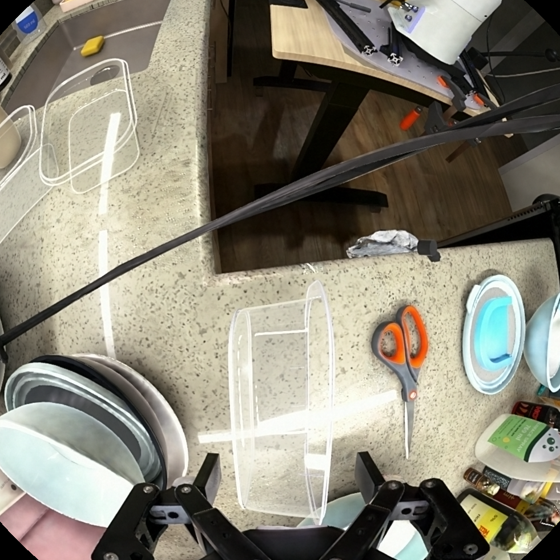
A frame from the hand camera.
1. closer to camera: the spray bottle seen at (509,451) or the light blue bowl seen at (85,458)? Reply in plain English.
Of the spray bottle seen at (509,451) and the light blue bowl seen at (85,458), the one in front from the camera's view is the light blue bowl.
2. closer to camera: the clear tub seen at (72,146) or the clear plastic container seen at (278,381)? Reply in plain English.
Of the clear tub seen at (72,146) and the clear plastic container seen at (278,381), the one in front from the camera's view is the clear plastic container.
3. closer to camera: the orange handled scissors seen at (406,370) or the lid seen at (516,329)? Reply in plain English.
Of the orange handled scissors seen at (406,370) and the lid seen at (516,329), the one in front from the camera's view is the orange handled scissors.
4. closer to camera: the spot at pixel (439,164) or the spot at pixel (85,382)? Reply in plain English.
Of the spot at pixel (439,164) and the spot at pixel (85,382), the one in front from the camera's view is the spot at pixel (85,382).
